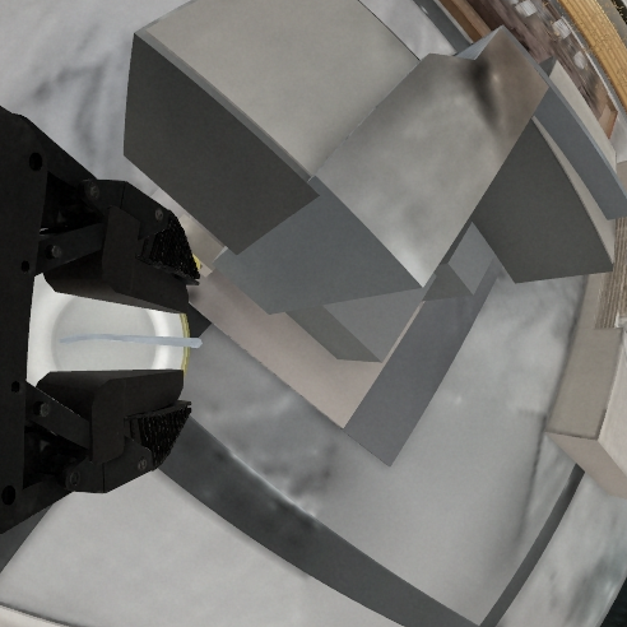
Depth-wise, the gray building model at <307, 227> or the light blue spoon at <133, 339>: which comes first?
The gray building model
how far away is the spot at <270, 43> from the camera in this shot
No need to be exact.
~4 inches
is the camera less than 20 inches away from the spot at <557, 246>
Yes
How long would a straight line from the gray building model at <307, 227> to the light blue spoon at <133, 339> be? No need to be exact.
~5 inches
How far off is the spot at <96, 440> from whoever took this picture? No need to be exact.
~4 inches
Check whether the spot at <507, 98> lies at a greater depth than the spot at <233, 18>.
Yes
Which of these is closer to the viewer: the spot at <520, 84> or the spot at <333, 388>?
The spot at <520, 84>
